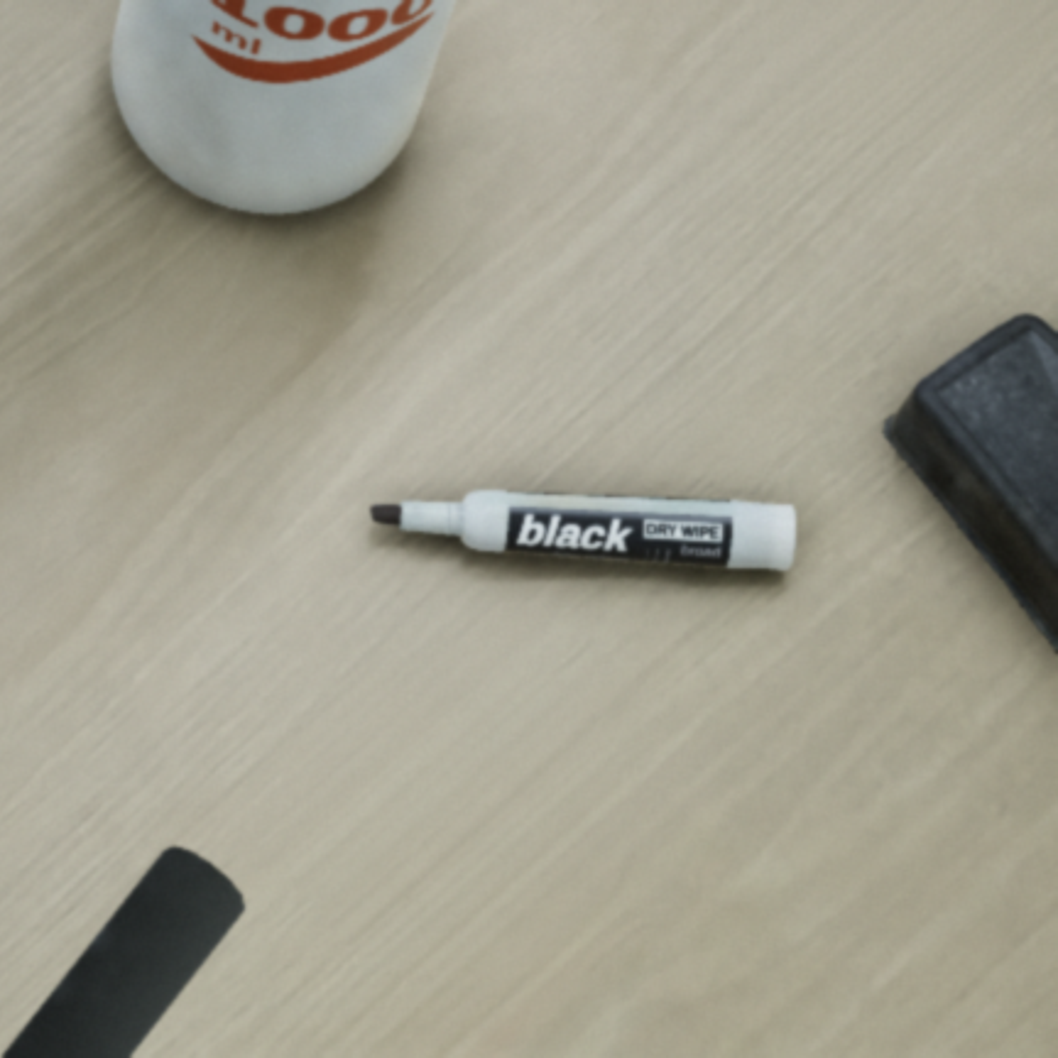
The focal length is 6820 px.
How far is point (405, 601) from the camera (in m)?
1.916
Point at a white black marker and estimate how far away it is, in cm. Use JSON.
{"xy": [603, 537], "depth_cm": 191.1}
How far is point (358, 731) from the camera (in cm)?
190.2
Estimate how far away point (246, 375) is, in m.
1.934
